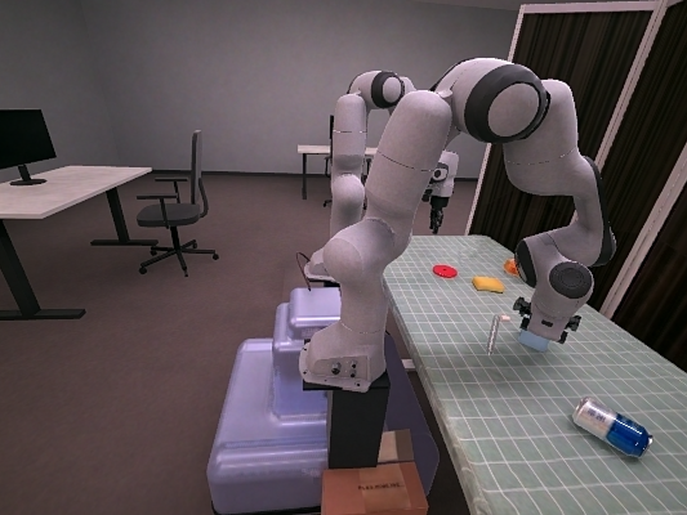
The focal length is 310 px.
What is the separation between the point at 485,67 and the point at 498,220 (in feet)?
4.59

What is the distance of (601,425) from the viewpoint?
2.108 feet

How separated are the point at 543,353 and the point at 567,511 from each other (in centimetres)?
42.9

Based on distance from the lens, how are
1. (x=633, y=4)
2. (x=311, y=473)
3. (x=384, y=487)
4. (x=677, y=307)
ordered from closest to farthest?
(x=384, y=487) → (x=311, y=473) → (x=677, y=307) → (x=633, y=4)

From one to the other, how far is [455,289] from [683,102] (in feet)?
3.13

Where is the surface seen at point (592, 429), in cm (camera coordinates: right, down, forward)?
(51.0, 35.2, 65.5)

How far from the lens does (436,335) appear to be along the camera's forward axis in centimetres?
93.6

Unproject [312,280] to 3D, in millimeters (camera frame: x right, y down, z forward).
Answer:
(-116, 84, 1175)

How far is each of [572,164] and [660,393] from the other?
2.216ft

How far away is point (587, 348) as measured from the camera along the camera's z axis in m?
0.93

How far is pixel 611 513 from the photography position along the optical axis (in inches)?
21.27

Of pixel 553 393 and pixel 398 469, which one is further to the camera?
pixel 398 469

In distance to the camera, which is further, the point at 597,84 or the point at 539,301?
the point at 597,84

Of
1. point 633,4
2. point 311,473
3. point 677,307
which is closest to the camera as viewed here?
point 311,473

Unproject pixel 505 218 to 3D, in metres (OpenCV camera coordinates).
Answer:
(0.865, -0.210, 1.688)

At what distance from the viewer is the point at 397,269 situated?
130.5 cm

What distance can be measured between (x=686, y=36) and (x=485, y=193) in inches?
32.35

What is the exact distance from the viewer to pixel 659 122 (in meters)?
1.16

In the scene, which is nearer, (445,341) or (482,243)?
(445,341)

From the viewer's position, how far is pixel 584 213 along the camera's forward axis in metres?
0.63

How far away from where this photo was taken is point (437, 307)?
42.18 inches

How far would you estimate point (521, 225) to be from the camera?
168.4 cm

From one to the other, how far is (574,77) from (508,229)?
2.358ft
